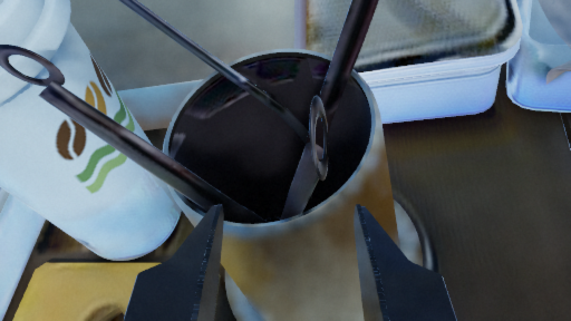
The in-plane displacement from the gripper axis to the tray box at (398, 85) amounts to 6.3 cm to the right and 5.2 cm down.
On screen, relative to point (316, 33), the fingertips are lower.
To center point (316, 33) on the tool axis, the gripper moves 1.7 cm to the right and 2.8 cm down.
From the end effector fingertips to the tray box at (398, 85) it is 21.2 cm.
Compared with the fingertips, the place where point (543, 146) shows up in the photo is higher.
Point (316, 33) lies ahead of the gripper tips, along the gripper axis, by 21.4 cm.
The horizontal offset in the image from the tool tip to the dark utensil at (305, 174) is 0.5 cm to the right.
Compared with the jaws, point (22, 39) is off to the left.
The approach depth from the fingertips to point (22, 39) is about 10.2 cm.
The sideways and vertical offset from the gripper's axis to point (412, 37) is 6.8 cm to the right and 2.4 cm down.
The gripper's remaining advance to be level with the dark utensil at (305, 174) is 3.1 cm.
